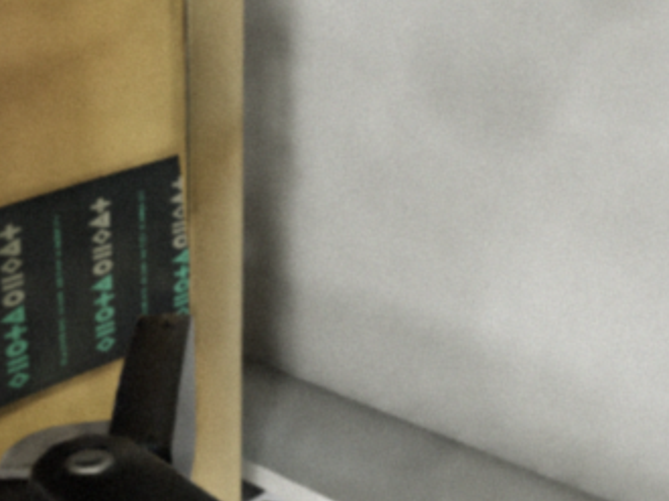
How far would the fingers have to move in a straight line to touch the point at <515, 41>, in centimetres? Roughly is fine. -> Looks like 36 centimeters.
How far would the fingers have to move in a straight line to touch the point at <467, 213>, in centimetres? Roughly is fine. -> Looks like 39 centimeters.
How far would the fingers have to move in a straight line to touch the point at <562, 467>, in centimetres? Roughly is fine. -> Looks like 41 centimeters.
